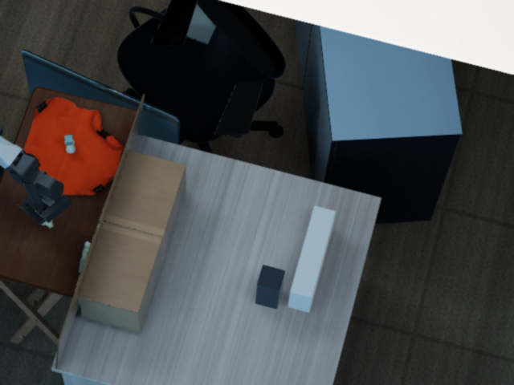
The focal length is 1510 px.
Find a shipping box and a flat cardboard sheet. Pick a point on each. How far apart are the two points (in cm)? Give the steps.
Shipping box: at (106, 288), depth ~ 438.7 cm
Flat cardboard sheet: at (68, 318), depth ~ 430.5 cm
Offset across the image ~ 12.9 cm
Depth offset = 438.7 - 430.5 = 8.2 cm
Distance = sqrt(offset across the image**2 + depth offset**2) = sqrt(12.9**2 + 8.2**2) = 15.3 cm
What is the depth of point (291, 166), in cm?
550.0
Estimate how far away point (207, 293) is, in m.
4.59
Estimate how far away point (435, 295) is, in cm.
531.1
